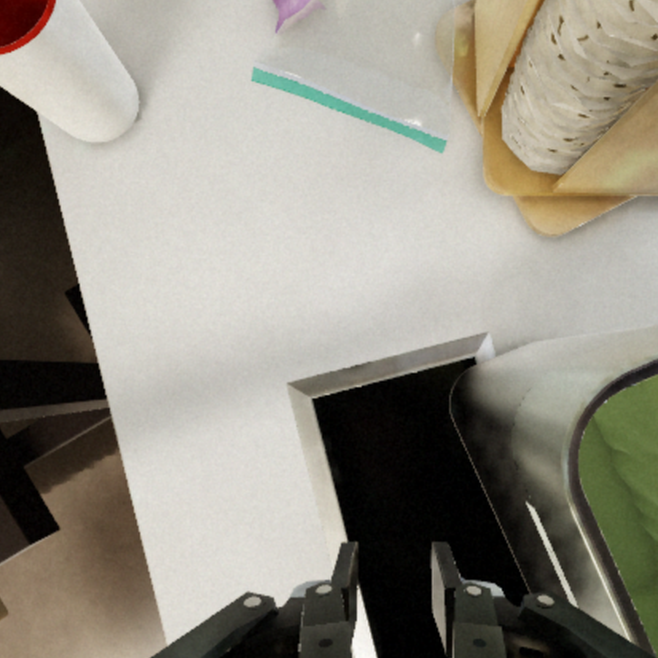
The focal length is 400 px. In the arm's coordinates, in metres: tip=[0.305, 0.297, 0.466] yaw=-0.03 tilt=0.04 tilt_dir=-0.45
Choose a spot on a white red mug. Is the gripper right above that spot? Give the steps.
White red mug: pixel (59, 37)
Where the gripper would land: (377, 426)
Error right in the image ≈ -0.211 m
Error up in the image ≈ 0.293 m
Image right, in the arm's axes = (cos(yaw), sin(yaw)) = (cos(-0.03), sin(-0.03)) = (1.000, -0.030)
Image up, in the arm's axes = (-sin(yaw), cos(yaw)) = (0.030, 1.000)
Move = error right * image right + error up * image up = -0.211 * (1.000, -0.030) + 0.293 * (0.030, 1.000) = (-0.202, 0.299) m
Goal = tip + move = (0.305, 0.297) + (-0.202, 0.299) = (0.103, 0.596) m
Length of the move = sqrt((-0.202)^2 + 0.299^2) = 0.361 m
Lined up (within 0.02 m)? 0.361 >= 0.02, so no
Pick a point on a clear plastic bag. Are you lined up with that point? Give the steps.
Clear plastic bag: pixel (408, 27)
Where the gripper would land: (377, 426)
Error right in the image ≈ 0.019 m
Error up in the image ≈ 0.360 m
Image right, in the arm's axes = (cos(yaw), sin(yaw)) = (cos(-0.03), sin(-0.03)) = (1.000, -0.030)
Image up, in the arm's axes = (-sin(yaw), cos(yaw)) = (0.030, 1.000)
Move = error right * image right + error up * image up = 0.019 * (1.000, -0.030) + 0.360 * (0.030, 1.000) = (0.030, 0.359) m
Goal = tip + move = (0.305, 0.297) + (0.030, 0.359) = (0.335, 0.656) m
Length of the move = sqrt(0.030^2 + 0.359^2) = 0.360 m
Lined up (within 0.02 m)? 0.360 >= 0.02, so no
